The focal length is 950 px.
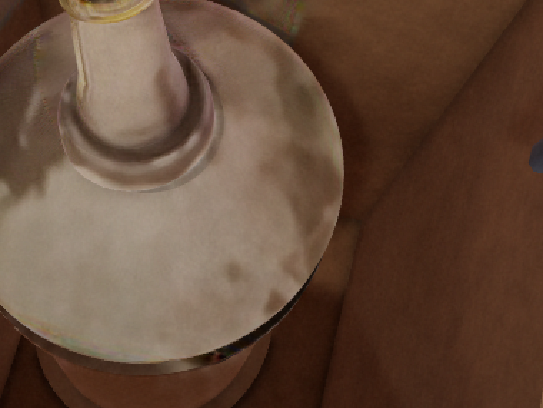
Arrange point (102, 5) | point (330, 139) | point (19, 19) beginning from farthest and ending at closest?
point (19, 19)
point (330, 139)
point (102, 5)

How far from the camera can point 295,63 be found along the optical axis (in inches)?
19.54

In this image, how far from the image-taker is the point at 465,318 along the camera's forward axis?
0.476 metres

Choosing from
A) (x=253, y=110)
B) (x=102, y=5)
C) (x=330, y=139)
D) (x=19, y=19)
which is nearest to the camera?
(x=102, y=5)

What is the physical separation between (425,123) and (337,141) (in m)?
0.206

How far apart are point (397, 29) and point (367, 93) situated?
0.305 feet

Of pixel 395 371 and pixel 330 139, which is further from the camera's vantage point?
pixel 395 371

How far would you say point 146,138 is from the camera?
388mm

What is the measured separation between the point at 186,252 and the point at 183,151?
0.060m

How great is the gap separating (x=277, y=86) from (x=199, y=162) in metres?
0.075

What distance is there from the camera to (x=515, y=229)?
0.434 meters

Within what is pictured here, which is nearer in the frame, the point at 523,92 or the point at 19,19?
the point at 523,92

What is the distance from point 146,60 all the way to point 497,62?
260mm

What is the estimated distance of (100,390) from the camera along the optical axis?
0.667 meters

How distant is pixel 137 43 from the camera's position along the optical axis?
33.8 centimetres

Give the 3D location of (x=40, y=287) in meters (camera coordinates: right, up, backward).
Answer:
(-0.109, -0.039, -0.442)

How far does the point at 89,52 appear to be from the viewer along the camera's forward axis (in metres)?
0.341

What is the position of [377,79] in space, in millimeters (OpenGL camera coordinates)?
(70, 82, -632)

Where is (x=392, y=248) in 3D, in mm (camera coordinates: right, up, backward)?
(91, -34, -716)

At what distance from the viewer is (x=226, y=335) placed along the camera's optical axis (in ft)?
1.503

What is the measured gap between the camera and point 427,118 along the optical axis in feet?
2.209

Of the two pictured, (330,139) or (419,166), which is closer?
(330,139)

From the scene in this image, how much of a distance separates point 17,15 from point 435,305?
301 millimetres
